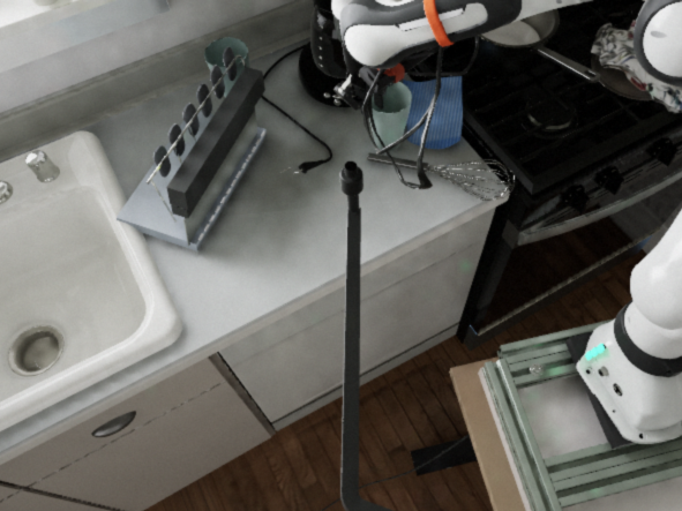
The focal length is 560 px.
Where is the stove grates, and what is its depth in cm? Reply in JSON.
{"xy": [582, 163], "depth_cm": 111.2}
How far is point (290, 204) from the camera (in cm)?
111.2
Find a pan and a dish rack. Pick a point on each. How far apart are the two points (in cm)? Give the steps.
Pan: pixel (516, 59), depth ≈ 116.3 cm
Dish rack: pixel (195, 159), depth ≈ 98.8 cm
Offset in the image plane ≈ 66.1 cm
Depth offset = 116.3 − 98.8 = 17.5 cm
Straight-line distance = √(offset in the image plane² + depth offset²) = √(66.1² + 17.5²) = 68.4 cm
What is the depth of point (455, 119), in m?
1.17
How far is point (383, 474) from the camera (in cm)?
173.4
